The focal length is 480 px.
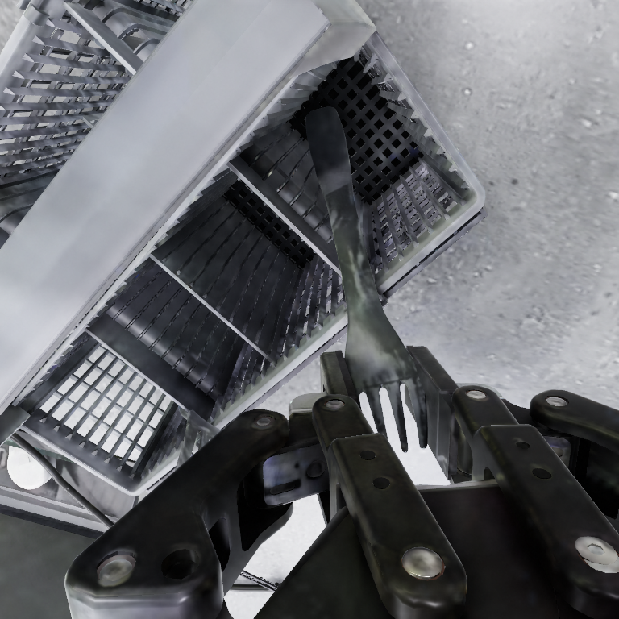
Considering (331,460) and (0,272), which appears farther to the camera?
(331,460)

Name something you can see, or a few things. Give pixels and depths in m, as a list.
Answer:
- black power cord (30, 450): 0.384 m
- dark gray basket (108, 247): 0.077 m

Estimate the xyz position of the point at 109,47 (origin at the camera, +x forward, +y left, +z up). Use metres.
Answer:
(0.160, 0.067, 0.087)

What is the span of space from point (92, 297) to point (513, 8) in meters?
0.253

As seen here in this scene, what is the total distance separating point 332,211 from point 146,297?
0.111 meters

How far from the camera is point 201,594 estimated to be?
0.071 m

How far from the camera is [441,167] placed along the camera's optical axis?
0.200 metres

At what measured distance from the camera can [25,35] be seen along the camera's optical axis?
154 mm

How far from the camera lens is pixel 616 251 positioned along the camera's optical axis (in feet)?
0.923

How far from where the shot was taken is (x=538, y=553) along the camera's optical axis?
0.246ft

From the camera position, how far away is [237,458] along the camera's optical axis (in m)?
0.102

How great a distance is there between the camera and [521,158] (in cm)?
26.5

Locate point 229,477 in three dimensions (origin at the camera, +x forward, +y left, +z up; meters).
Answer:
(0.097, 0.016, -0.034)

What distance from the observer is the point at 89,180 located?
7.4cm

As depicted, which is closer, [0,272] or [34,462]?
[0,272]

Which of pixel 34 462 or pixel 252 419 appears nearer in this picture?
pixel 252 419

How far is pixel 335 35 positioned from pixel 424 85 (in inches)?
7.70

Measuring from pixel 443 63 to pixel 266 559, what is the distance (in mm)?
413
